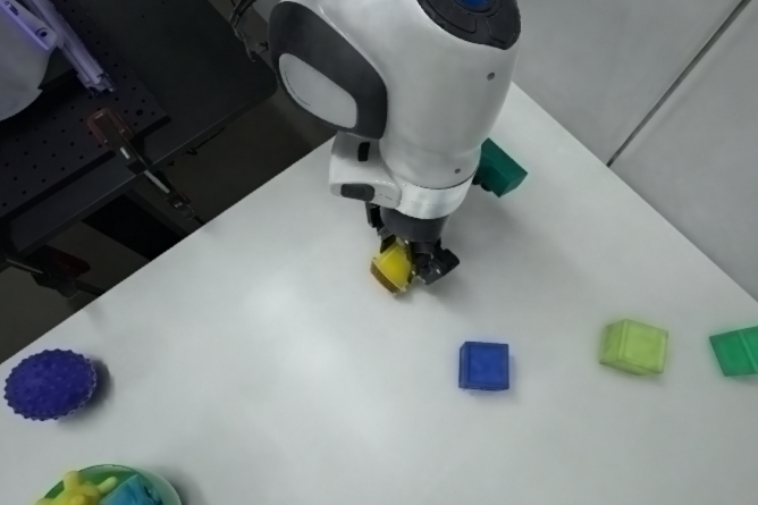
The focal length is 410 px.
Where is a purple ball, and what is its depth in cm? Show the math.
Pixel: (45, 388)
Opposite edges: (38, 353), (62, 416)
Size in the image = √((62 − 38)² + (416 − 353)²) = 67 px
Actual size ≈ 8.1 cm
Depth = focal length × actual size / size in the image = 410 × 8.1 / 67 = 49.6 cm
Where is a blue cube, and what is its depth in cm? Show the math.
Pixel: (491, 365)
Opposite edges: (459, 365), (508, 367)
Size in the image = √((508 − 459)² + (367 − 365)²) = 49 px
Actual size ≈ 6.2 cm
Depth = focal length × actual size / size in the image = 410 × 6.2 / 49 = 51.9 cm
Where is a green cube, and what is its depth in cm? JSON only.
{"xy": [734, 348], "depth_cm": 51.7}
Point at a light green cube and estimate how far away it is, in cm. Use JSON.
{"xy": [643, 343], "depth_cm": 50.1}
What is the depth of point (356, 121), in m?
0.294
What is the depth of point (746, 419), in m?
0.526
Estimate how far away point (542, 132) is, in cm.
65.5
